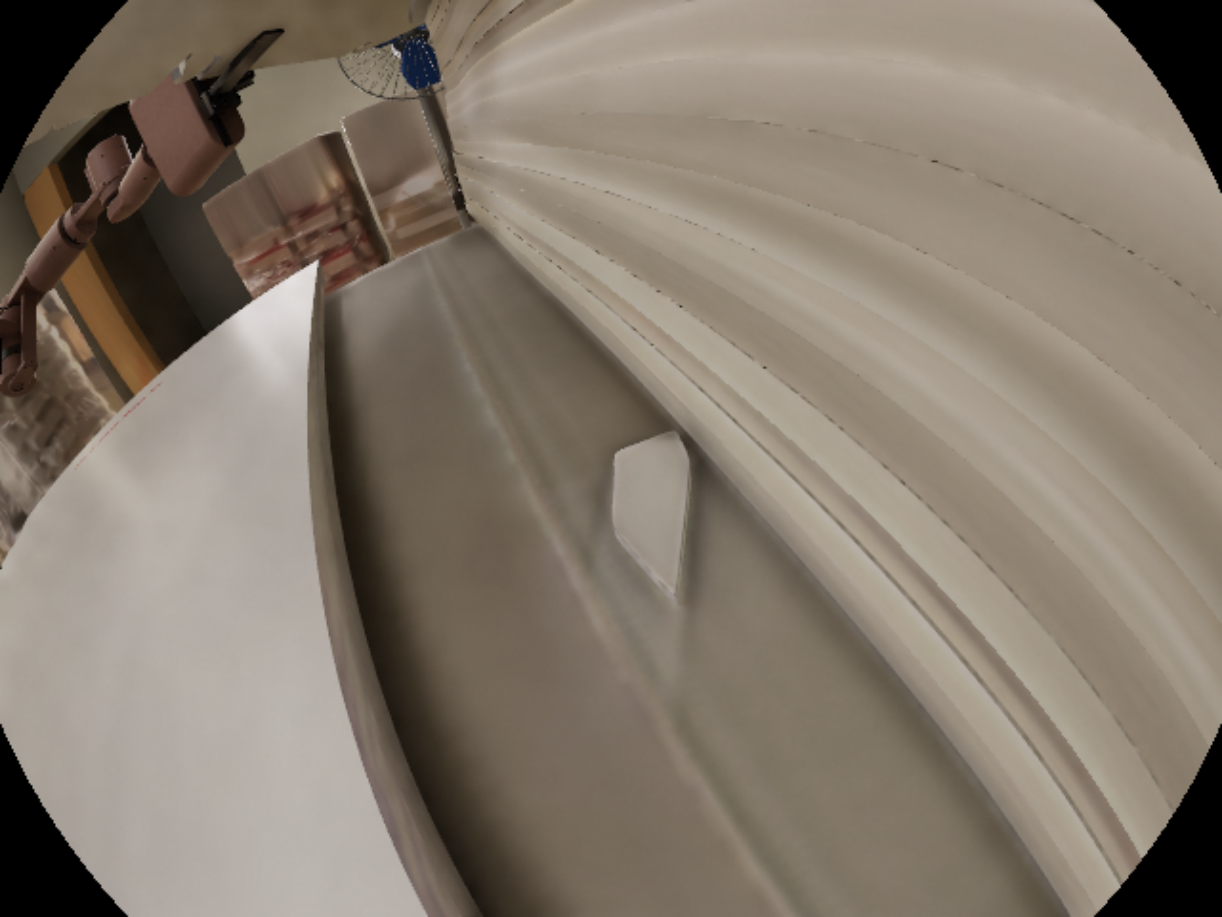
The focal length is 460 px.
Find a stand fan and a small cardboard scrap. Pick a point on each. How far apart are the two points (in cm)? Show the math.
Stand fan: pixel (409, 44), depth ≈ 87.6 cm
Small cardboard scrap: pixel (659, 537), depth ≈ 7.4 cm
Offset across the image ≈ 138.6 cm
Depth offset = 87.6 − 7.4 = 80.2 cm
Distance = √(offset across the image² + depth offset²) = √(138.6² + 80.2²) = 160.1 cm
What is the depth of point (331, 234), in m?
1.14
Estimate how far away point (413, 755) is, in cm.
5.8
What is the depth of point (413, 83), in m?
0.96
